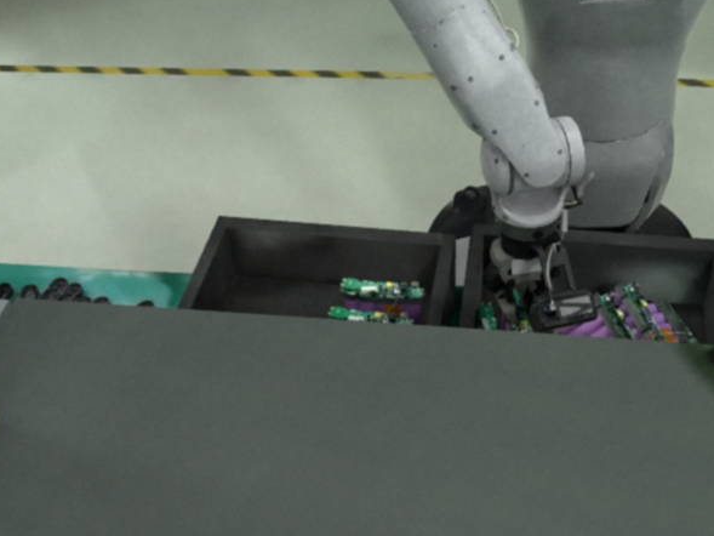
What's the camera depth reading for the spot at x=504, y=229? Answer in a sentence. By my estimate, the spot at x=504, y=229 is 1.08m from the camera.
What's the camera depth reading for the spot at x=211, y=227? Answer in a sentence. By my estimate, the spot at x=211, y=227 is 2.68m from the camera.
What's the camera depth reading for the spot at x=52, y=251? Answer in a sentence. By my estimate, the spot at x=52, y=251 is 2.65m from the camera.
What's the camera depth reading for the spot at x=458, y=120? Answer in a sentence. By my estimate, the spot at x=458, y=120 is 3.00m from the camera.
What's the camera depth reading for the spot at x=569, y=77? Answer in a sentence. By my estimate, the spot at x=569, y=77 is 1.27m from the camera.
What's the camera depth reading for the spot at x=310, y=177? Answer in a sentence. By my estimate, the spot at x=310, y=177 is 2.83m from the camera.
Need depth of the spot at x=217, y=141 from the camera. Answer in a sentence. Looking through the camera, the spot at x=217, y=141 is about 3.00m away.
